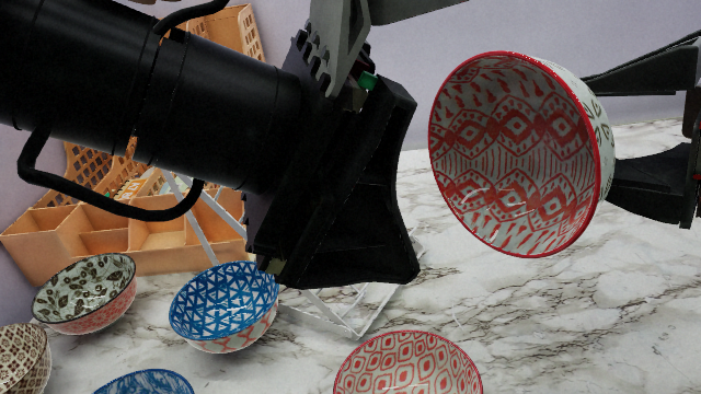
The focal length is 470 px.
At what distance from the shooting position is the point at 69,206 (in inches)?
26.36

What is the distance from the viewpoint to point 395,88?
0.181 meters

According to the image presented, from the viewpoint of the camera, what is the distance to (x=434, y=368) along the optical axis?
1.392 ft

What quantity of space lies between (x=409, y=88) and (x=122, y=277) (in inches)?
21.17

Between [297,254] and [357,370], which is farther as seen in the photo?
[357,370]

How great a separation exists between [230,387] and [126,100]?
1.263ft

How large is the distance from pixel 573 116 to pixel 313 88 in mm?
166

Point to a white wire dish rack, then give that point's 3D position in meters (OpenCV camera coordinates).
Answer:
[318,321], at (-0.035, 0.134, 0.511)

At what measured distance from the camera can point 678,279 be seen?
0.501 meters

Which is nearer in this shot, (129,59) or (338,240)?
(129,59)

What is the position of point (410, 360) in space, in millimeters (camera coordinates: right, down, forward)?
(54, 149, 433)

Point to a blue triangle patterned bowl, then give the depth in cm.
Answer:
(229, 315), 54.4 cm

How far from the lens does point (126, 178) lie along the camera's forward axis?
784 millimetres

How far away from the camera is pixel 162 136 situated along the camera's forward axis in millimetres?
175

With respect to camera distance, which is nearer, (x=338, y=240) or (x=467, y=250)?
(x=338, y=240)

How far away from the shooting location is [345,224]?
227 mm

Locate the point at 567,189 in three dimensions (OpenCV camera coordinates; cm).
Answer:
(13.0, -0.4, 28.5)

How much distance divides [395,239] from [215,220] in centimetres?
47.9

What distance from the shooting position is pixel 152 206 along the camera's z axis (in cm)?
66.3
